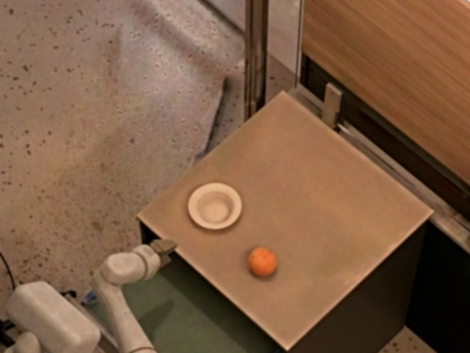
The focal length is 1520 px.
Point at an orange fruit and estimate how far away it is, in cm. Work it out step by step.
Location: (260, 264)
Opposite edges: (262, 247), (262, 275)
Size in the image = 275 - 247 = 28 px
Actual size: about 7.9 cm
Depth = focal length * actual size / size in the image = 1520 * 7.9 / 28 = 428.9 cm
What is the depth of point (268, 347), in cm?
450.3
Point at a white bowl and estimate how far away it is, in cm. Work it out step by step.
Location: (209, 208)
Opposite edges: (188, 206), (241, 206)
Size in the image = 241 - 188 = 53 px
Actual size: about 15.5 cm
Depth = focal length * actual size / size in the image = 1520 * 15.5 / 53 = 444.5 cm
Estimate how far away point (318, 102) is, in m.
4.757
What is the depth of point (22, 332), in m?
5.193
